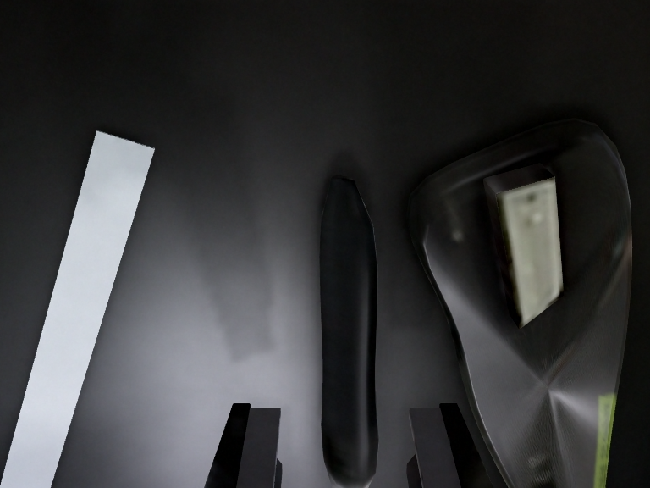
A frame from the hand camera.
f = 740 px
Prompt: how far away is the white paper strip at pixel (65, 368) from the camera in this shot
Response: 19.3 cm.

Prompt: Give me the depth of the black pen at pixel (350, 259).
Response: 17.9 cm.

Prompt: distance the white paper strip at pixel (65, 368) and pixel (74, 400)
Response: 1.1 cm.

